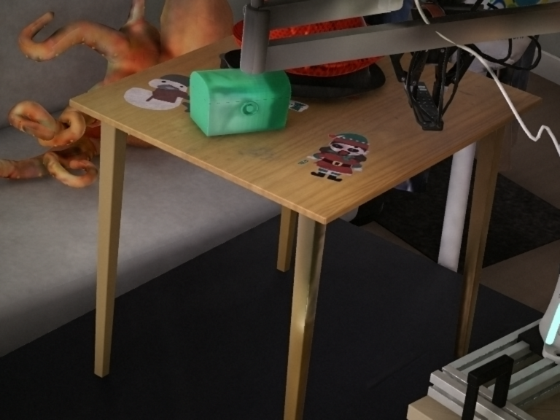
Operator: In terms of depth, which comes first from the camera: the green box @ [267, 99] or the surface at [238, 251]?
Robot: green box @ [267, 99]
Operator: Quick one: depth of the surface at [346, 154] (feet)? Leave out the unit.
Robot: 8.1
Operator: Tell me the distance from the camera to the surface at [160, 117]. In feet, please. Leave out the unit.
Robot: 8.3
